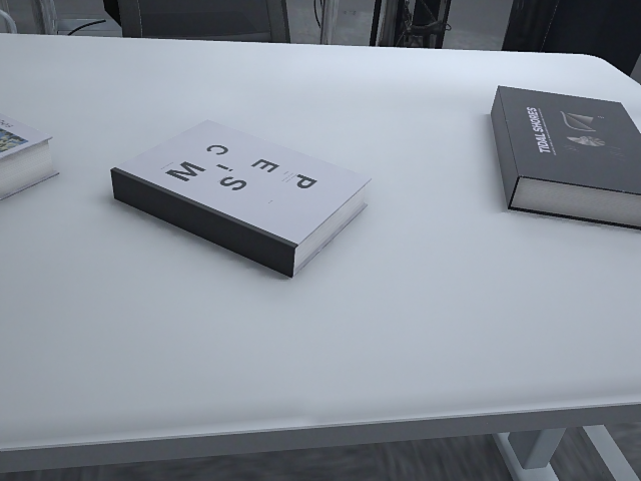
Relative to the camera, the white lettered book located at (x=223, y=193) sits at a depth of 58.1 cm.
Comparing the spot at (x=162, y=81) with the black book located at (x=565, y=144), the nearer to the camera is the black book located at (x=565, y=144).
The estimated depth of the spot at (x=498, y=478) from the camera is 120.9 cm.
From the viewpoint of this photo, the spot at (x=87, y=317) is 48.2 cm away.
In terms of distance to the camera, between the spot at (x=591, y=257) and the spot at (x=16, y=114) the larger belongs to the spot at (x=16, y=114).
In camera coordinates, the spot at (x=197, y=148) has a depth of 64.9 cm.
